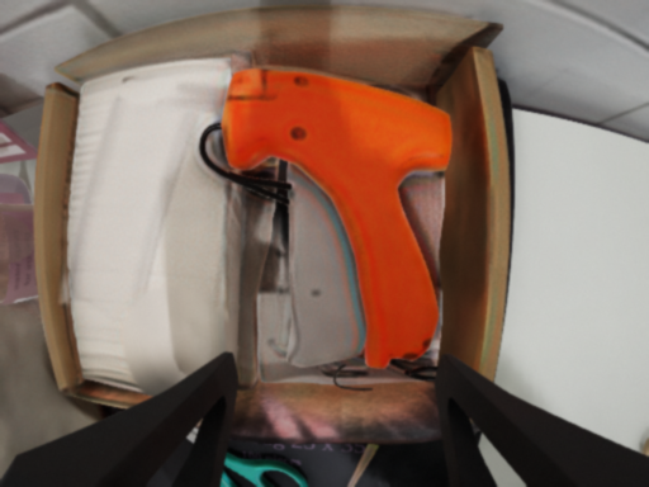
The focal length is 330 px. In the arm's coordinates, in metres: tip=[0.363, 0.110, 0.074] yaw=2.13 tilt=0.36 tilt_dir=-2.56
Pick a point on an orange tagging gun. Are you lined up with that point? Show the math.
Orange tagging gun: pixel (347, 275)
Going straight down, the gripper lands at: (337, 341)
Offset right in the image ≈ 0.004 m
Offset up in the image ≈ 0.027 m
Image right, in the arm's axes = (cos(yaw), sin(yaw)) = (cos(2.13), sin(2.13)) = (-0.531, 0.848)
Image up, in the arm's axes = (-sin(yaw), cos(yaw)) = (-0.848, -0.531)
Move = offset right × image right + offset up × image up = 0.004 × (-0.531, 0.848) + 0.027 × (-0.848, -0.531) = (-0.025, -0.011) m
New position = tip + move = (0.363, 0.110) + (-0.025, -0.011) = (0.338, 0.099) m
Length of the move = √((-0.025)² + (-0.011)²) = 0.027 m
Lined up (within 0.02 m)? 0.027 ≥ 0.02, so no
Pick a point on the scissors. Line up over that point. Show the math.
Scissors: pixel (245, 469)
Going straight down, the gripper lands at: (337, 341)
Offset right in the image ≈ -0.056 m
Offset up in the image ≈ -0.104 m
Image right, in the arm's axes = (cos(yaw), sin(yaw)) = (cos(2.13), sin(2.13)) = (-0.531, 0.848)
Image up, in the arm's axes = (-sin(yaw), cos(yaw)) = (-0.848, -0.531)
Move = offset right × image right + offset up × image up = -0.056 × (-0.531, 0.848) + (-0.104) × (-0.848, -0.531) = (0.118, 0.008) m
New position = tip + move = (0.363, 0.110) + (0.118, 0.008) = (0.481, 0.118) m
Length of the move = √(0.118² + 0.008²) = 0.118 m
Already lined up (within 0.02 m)? 0.118 ≥ 0.02, so no
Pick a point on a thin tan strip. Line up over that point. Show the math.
Thin tan strip: pixel (359, 469)
Going straight down, the gripper lands at: (337, 341)
Offset right in the image ≈ 0.016 m
Offset up in the image ≈ -0.103 m
Image right, in the arm's axes = (cos(yaw), sin(yaw)) = (cos(2.13), sin(2.13)) = (-0.531, 0.848)
Image up, in the arm's axes = (-sin(yaw), cos(yaw)) = (-0.848, -0.531)
Move = offset right × image right + offset up × image up = 0.016 × (-0.531, 0.848) + (-0.103) × (-0.848, -0.531) = (0.079, 0.068) m
New position = tip + move = (0.363, 0.110) + (0.079, 0.068) = (0.442, 0.178) m
Length of the move = √(0.079² + 0.068²) = 0.104 m
Already lined up (within 0.02 m)? 0.104 ≥ 0.02, so no
